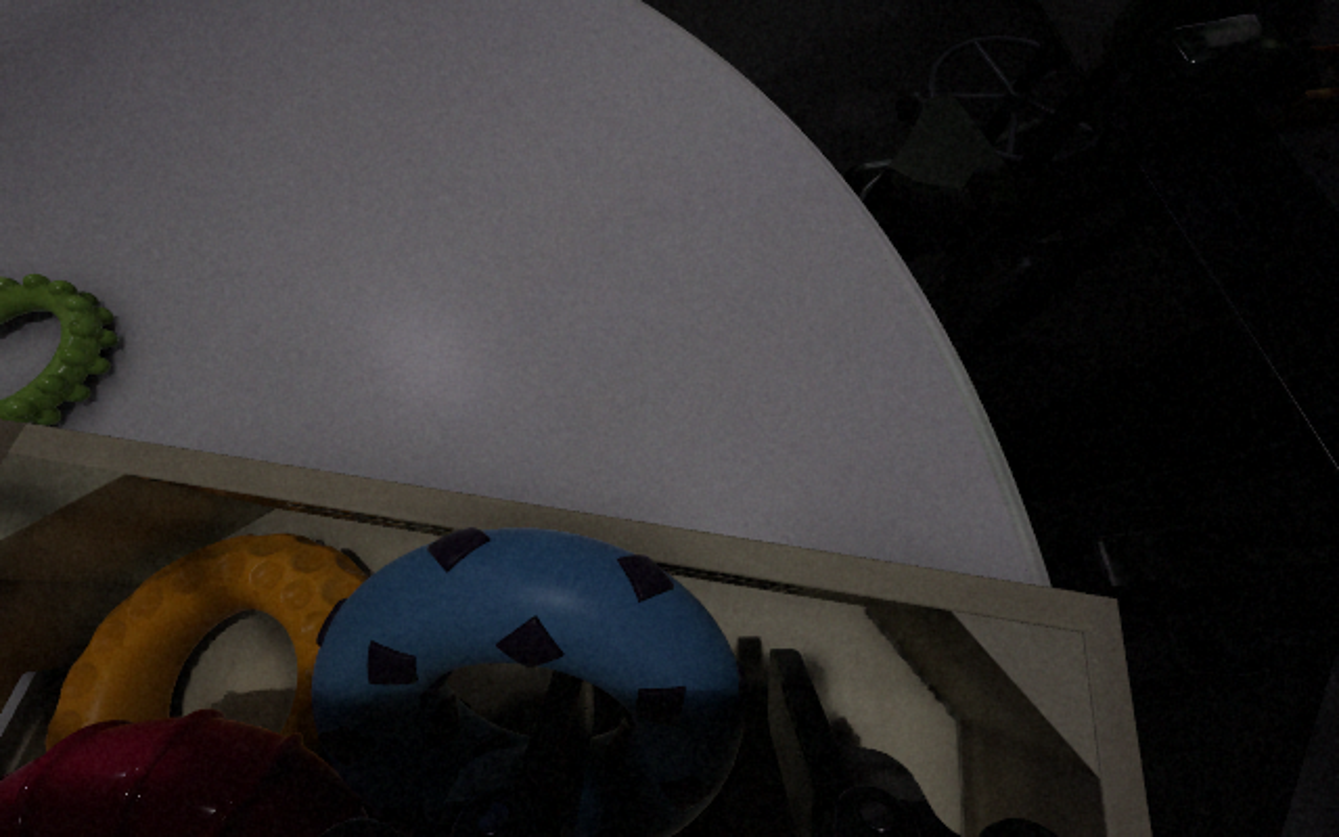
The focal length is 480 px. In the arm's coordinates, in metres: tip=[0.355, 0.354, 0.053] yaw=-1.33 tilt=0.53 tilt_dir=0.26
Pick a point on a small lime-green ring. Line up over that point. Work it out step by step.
Small lime-green ring: at (40, 411)
Where the gripper would land: (679, 673)
Offset right in the picture ≈ -0.232 m
Offset up in the picture ≈ 0.081 m
Picture right, in the arm's axes = (cos(yaw), sin(yaw)) = (cos(-1.33), sin(-1.33)) = (0.238, -0.971)
Picture up, in the arm's axes = (-sin(yaw), cos(yaw)) = (0.971, 0.238)
Move = offset right × picture right + offset up × picture up = -0.232 × (0.238, -0.971) + 0.081 × (0.971, 0.238) = (0.023, 0.245) m
New position = tip + move = (0.355, 0.354) + (0.023, 0.245) = (0.378, 0.599) m
Length of the move = √(0.023² + 0.245²) = 0.246 m
Lined up to begin with (within 0.02 m)? 0.246 ≥ 0.02, so no
